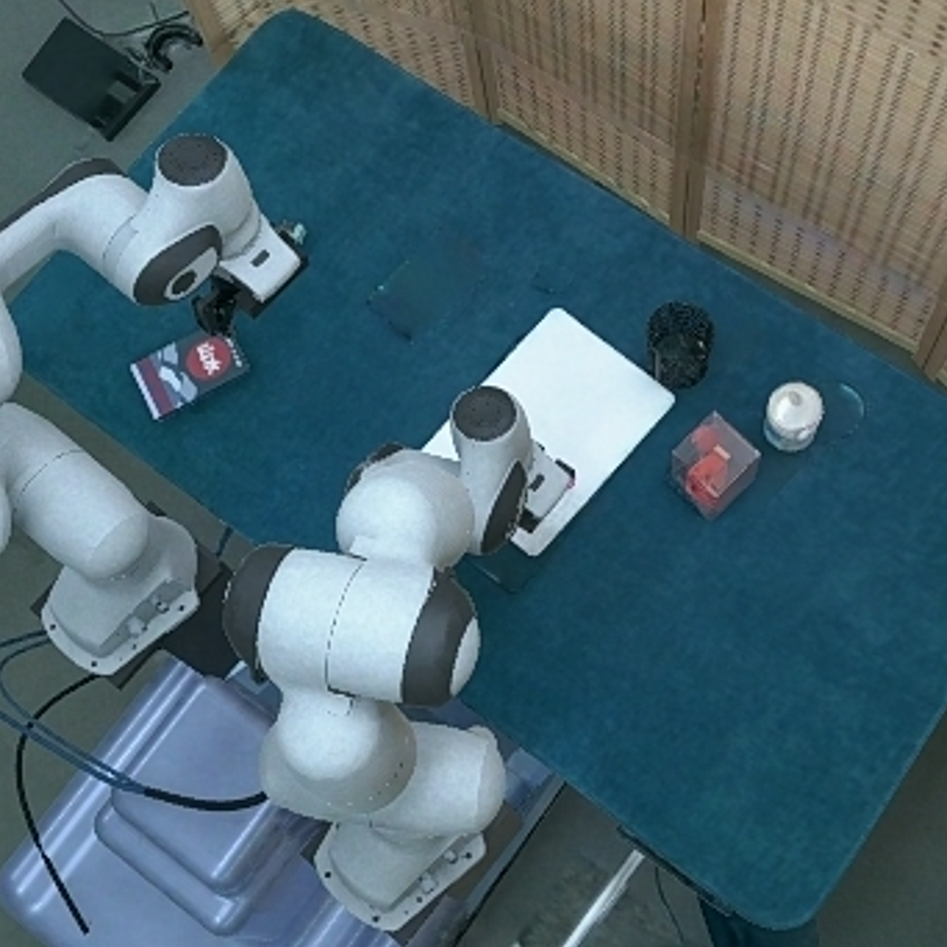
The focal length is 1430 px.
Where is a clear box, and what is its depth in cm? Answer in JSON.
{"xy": [715, 465], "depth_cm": 181.9}
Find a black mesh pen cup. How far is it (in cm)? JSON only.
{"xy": [670, 351], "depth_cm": 198.8}
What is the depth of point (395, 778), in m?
1.290
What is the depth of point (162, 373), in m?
2.030
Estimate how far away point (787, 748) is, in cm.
178.5
